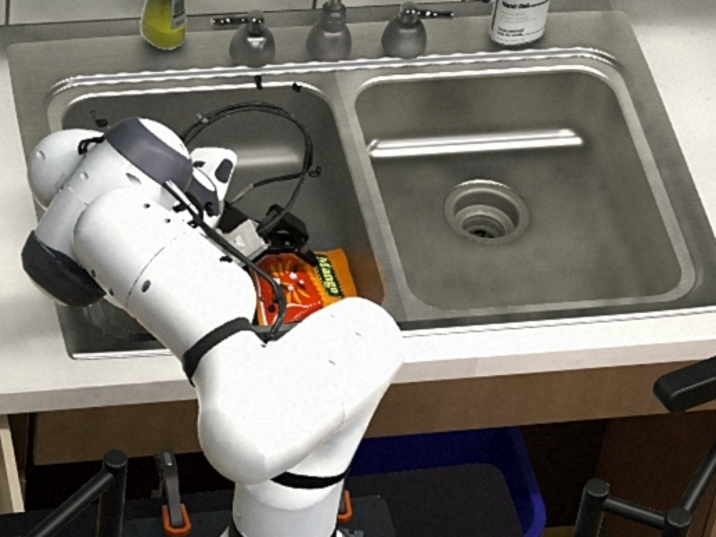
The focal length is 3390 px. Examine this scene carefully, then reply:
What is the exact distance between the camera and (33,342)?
156.54 inches

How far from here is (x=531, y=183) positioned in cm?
445.0

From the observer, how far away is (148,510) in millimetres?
3793

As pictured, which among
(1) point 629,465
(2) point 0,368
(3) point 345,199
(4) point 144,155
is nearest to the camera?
(4) point 144,155

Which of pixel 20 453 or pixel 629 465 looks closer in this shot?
pixel 20 453

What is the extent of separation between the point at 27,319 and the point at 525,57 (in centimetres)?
81.9

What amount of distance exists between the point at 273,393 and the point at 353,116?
1.02m

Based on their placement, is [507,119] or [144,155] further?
[507,119]

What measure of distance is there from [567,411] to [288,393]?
91.0 cm

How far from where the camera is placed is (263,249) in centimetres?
404.3

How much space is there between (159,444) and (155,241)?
691 millimetres

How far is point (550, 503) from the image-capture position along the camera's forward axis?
4968mm

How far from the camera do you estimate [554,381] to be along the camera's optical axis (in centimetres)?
415.7

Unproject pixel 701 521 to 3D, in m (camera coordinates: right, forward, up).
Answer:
(0.454, 4.476, -0.334)

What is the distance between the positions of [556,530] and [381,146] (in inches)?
32.65

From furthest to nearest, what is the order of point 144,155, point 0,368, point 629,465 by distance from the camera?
point 629,465, point 0,368, point 144,155

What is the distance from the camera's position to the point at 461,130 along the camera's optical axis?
14.644ft

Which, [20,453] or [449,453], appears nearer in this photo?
[20,453]

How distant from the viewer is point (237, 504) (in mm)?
3530

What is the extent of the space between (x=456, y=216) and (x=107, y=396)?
674 mm

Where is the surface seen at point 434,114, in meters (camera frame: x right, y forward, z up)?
(0.100, 4.435, 0.202)

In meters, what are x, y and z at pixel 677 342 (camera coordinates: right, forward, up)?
(0.387, 4.099, -0.090)

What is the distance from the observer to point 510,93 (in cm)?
443.9
